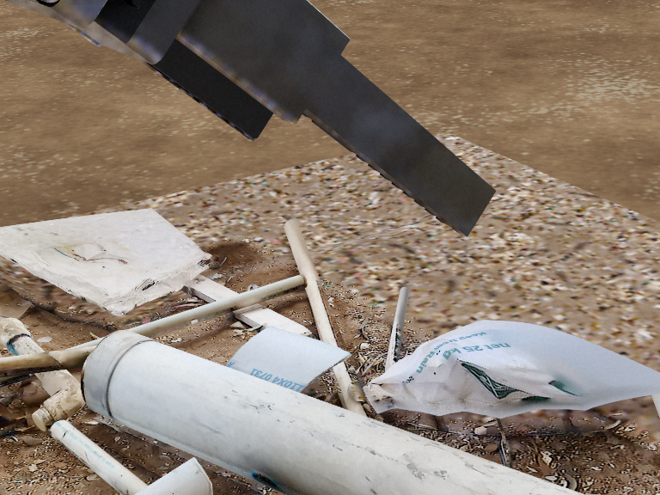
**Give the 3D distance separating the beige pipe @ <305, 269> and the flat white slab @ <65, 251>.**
0.42 m.

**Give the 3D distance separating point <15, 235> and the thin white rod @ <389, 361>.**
0.78 m.

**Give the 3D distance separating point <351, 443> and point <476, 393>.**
0.23 m.

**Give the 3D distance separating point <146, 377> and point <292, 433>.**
0.23 m.

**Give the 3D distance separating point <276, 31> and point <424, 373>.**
1.21 m.

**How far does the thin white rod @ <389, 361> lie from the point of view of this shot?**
1.53 m.

